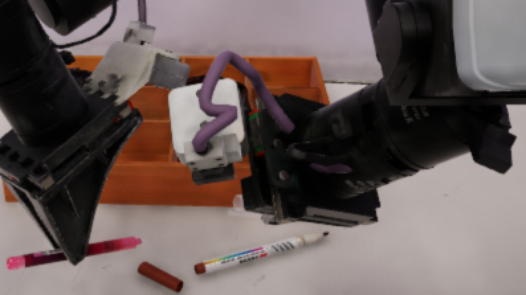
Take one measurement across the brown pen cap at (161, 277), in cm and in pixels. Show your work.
True span ≈ 4.3 cm
Opposite edges: (139, 266), (182, 287)
Span in the image = √((182 - 139)² + (287 - 266)²) = 48 px
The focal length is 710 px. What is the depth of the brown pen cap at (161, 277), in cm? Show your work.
Distance = focal length · true span / span in the image = 710 · 4.3 / 48 = 63.6 cm
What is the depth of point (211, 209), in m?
0.72
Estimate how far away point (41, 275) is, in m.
0.64
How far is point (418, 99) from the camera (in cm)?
35.1
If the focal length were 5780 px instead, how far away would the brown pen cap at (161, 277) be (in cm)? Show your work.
Distance = focal length · true span / span in the image = 5780 · 4.3 / 48 = 517.8 cm
